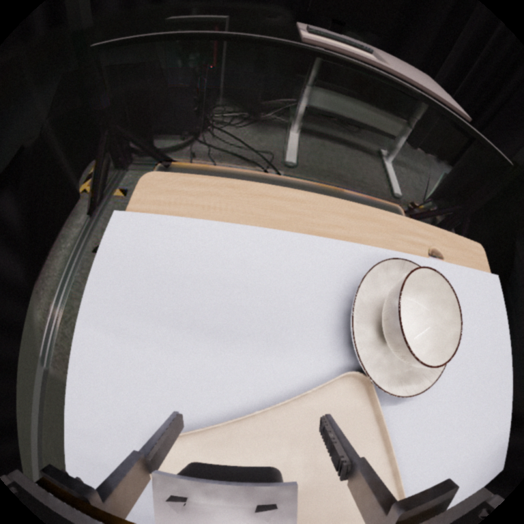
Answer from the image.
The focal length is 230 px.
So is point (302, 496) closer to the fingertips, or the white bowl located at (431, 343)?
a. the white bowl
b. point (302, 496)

b. point (302, 496)

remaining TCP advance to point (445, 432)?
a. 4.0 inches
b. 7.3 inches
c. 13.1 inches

a. 4.0 inches

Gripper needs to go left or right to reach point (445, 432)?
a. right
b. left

a. right

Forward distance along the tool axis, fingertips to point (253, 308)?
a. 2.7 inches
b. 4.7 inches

b. 4.7 inches

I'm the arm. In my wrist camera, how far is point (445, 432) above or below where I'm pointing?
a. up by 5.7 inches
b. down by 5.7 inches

b. down by 5.7 inches

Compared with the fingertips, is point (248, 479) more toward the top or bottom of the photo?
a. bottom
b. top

a. bottom

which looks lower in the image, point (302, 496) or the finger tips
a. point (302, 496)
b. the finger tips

a. point (302, 496)

